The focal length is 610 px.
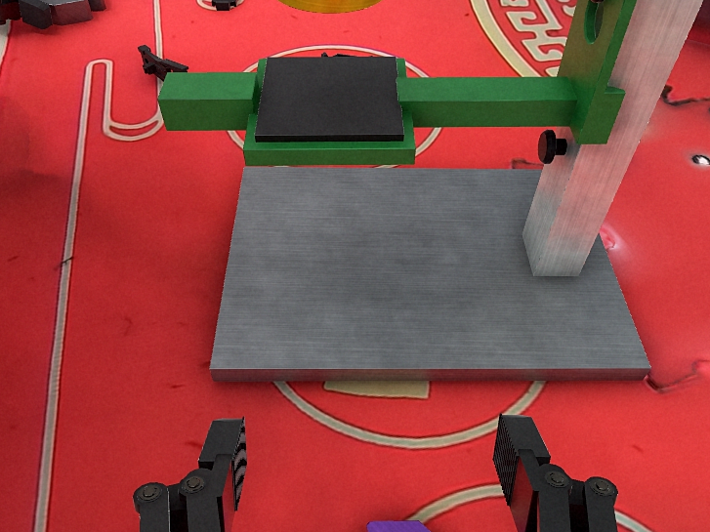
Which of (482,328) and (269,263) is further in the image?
(269,263)

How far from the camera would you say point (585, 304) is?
0.911 ft

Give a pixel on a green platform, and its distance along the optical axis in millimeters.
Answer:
(370, 96), 227 millimeters

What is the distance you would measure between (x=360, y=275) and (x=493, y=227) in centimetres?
7.5

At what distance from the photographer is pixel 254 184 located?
32.7 cm

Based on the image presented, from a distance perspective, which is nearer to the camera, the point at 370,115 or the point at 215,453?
the point at 215,453

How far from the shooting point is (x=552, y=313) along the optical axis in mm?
274

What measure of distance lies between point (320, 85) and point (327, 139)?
3.1cm

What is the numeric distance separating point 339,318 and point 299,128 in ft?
0.300

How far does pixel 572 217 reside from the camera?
0.259 meters

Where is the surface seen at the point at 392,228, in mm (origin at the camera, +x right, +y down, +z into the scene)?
(19, -19, 307)

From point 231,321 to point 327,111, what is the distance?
4.04 inches

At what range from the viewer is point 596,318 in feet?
0.893

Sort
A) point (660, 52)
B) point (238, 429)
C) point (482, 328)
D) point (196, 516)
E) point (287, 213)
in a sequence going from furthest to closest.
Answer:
1. point (287, 213)
2. point (482, 328)
3. point (660, 52)
4. point (238, 429)
5. point (196, 516)

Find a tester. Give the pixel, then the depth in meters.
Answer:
(414, 263), 0.292 meters

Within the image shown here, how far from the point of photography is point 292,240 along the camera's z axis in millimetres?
301

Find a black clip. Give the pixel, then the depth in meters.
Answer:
(161,70), 0.397 meters

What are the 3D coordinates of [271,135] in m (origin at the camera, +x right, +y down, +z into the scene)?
(-0.029, -0.045, 0.212)

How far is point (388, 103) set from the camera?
224mm

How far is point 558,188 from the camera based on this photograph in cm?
25.5
